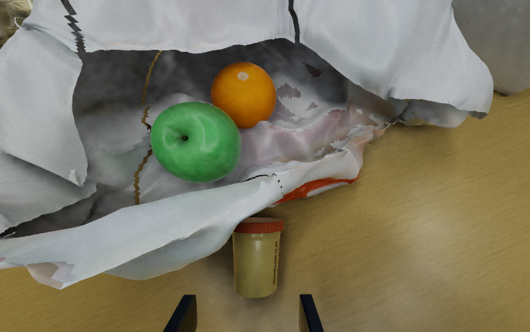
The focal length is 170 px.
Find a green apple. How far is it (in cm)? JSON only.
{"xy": [192, 133], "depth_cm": 13.8}
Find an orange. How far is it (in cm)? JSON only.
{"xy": [258, 96], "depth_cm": 17.3}
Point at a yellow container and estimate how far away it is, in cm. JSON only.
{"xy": [247, 277], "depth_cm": 13.2}
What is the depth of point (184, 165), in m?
0.14
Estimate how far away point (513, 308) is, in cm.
15.6
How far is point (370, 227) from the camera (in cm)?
18.1
